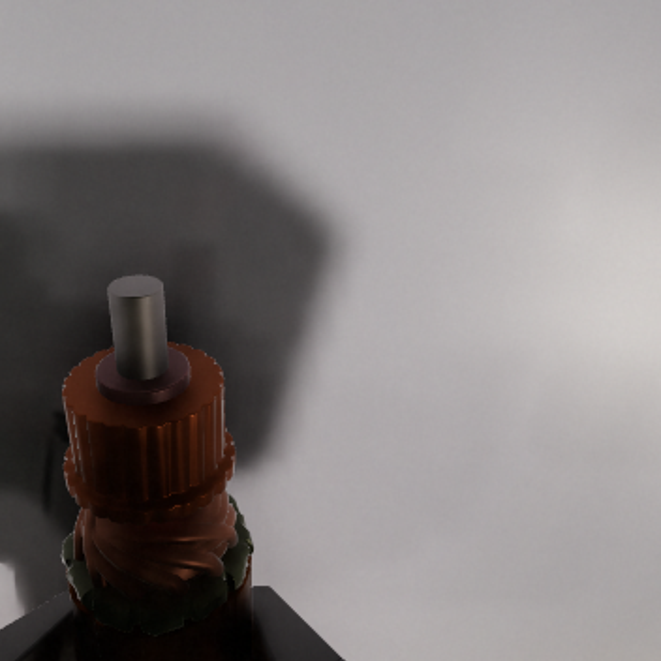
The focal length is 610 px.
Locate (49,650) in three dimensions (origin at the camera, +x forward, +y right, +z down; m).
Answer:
(0.094, -0.046, 0.052)

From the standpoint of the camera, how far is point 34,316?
9.8 cm

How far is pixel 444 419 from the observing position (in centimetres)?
12.1

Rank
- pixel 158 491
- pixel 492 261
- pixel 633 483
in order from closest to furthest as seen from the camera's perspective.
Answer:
1. pixel 158 491
2. pixel 492 261
3. pixel 633 483

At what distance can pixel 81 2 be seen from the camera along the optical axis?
0.258 ft

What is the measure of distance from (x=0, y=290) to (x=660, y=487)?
0.133 meters

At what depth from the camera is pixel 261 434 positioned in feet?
0.382

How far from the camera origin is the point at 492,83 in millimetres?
93

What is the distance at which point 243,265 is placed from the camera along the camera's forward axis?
100mm

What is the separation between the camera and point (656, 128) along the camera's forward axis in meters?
0.100

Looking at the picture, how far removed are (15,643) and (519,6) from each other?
11.9 centimetres

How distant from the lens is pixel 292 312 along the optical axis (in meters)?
0.105

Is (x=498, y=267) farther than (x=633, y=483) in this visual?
No

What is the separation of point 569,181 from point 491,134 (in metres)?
0.015

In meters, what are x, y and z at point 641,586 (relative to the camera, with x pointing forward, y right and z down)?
(0.152, 0.069, 0.059)

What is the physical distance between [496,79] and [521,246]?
27 millimetres
